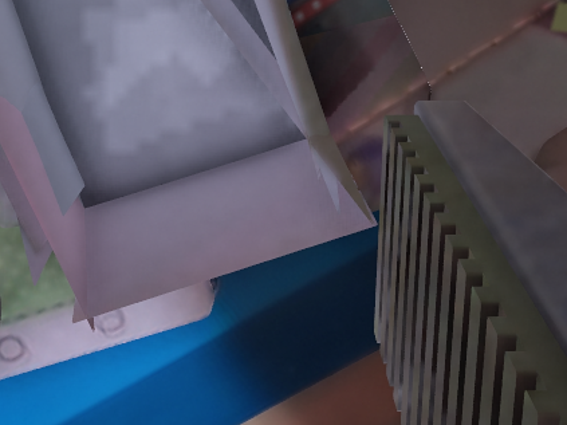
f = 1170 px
Q: Depth of the small open paper box seen at 156,129 from the viewer?
[a] 11 cm
[b] 21 cm
A: [b]
Q: i need the depth for the spot at 158,107
[a] 42 cm
[b] 21 cm
[c] 82 cm
[d] 11 cm
A: [b]
Q: The spot at 71,11 is how far from the camera?
[a] 44 cm
[b] 21 cm
A: [b]
Q: Find the distance between the spot at 97,318 and the camera.
[a] 86 cm
[b] 44 cm
[c] 23 cm
A: [c]
Q: how far between the spot at 186,414 and the small open paper box seen at 156,129
[a] 7 cm
[b] 3 cm
[c] 13 cm
A: [a]
Q: The spot at 322,54 — depth?
[a] 14 cm
[b] 35 cm
[c] 22 cm
[d] 8 cm
A: [c]
